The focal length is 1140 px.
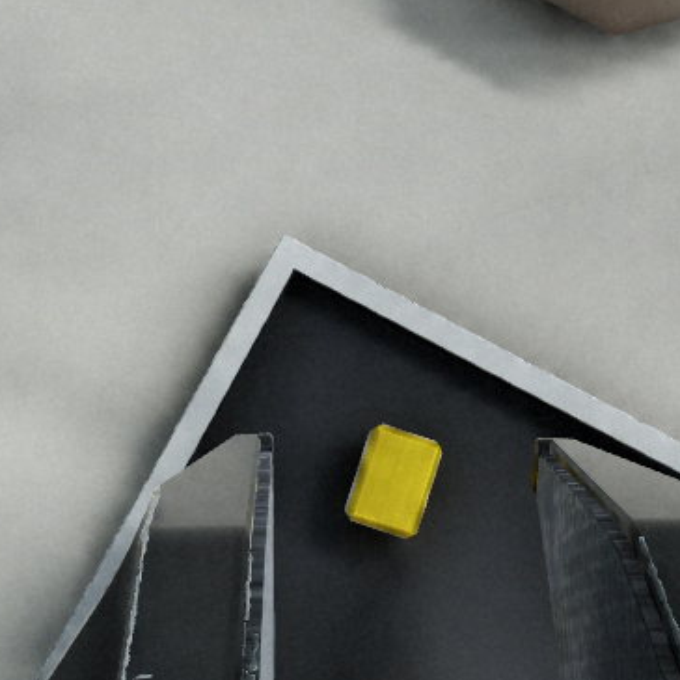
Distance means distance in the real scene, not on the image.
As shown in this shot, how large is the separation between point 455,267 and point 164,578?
0.076 m

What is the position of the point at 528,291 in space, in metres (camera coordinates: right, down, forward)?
(0.023, -0.006, 0.139)

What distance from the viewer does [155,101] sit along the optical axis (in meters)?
0.141

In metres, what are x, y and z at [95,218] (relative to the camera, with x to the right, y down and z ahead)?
(-0.030, -0.015, 0.139)

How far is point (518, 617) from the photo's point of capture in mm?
128

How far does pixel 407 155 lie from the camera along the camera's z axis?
0.141 metres

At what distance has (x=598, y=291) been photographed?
13.9cm

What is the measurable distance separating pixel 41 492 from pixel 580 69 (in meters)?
0.083

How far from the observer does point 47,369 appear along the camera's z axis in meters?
0.136

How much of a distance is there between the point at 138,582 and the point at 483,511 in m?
0.066

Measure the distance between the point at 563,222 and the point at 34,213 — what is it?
0.064 m

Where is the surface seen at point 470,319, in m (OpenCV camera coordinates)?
(0.016, -0.002, 0.138)

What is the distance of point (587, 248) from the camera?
140 mm

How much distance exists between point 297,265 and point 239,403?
17mm

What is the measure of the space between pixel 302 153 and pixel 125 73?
2.4 centimetres

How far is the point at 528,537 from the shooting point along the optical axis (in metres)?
0.130

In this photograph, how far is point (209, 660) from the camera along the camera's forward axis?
2.60 inches

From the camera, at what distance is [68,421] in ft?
0.443
